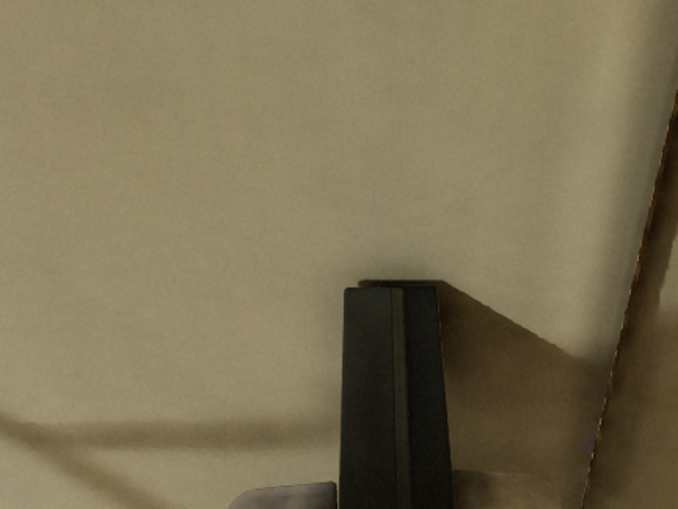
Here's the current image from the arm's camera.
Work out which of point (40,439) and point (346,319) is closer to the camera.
Point (346,319)
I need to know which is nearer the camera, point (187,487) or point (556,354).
Point (556,354)
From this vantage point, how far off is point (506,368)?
Approx. 5.7 inches
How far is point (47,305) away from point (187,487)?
Approx. 1.7 inches
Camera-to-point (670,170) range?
Approx. 5.3 inches
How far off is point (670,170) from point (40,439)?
Approx. 3.9 inches
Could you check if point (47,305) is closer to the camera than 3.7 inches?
No
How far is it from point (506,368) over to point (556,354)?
Approx. 0.3 inches
